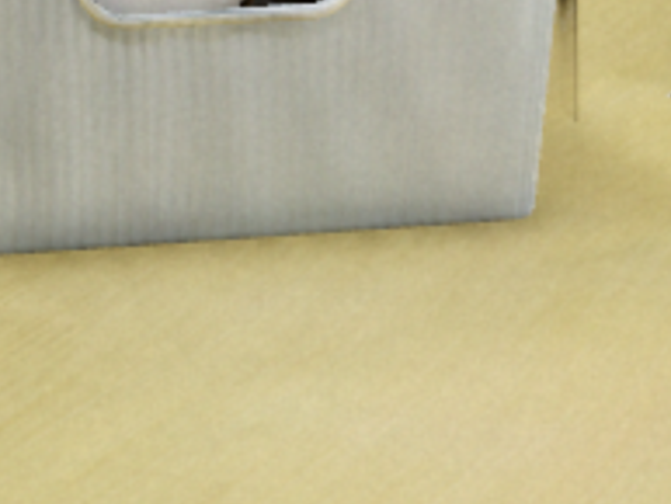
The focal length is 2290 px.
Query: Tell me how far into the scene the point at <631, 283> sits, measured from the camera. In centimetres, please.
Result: 87.3 centimeters
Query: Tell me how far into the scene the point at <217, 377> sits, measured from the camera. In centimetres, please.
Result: 78.1 centimeters
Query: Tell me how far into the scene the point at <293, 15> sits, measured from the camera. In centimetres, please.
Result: 86.8 centimeters
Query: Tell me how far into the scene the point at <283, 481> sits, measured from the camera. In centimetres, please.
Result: 71.1 centimeters
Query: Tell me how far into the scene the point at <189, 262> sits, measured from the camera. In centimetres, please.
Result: 88.0 centimeters
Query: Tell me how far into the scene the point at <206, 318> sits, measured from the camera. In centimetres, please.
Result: 82.9 centimeters
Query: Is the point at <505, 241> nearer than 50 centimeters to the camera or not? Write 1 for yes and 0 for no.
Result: 0
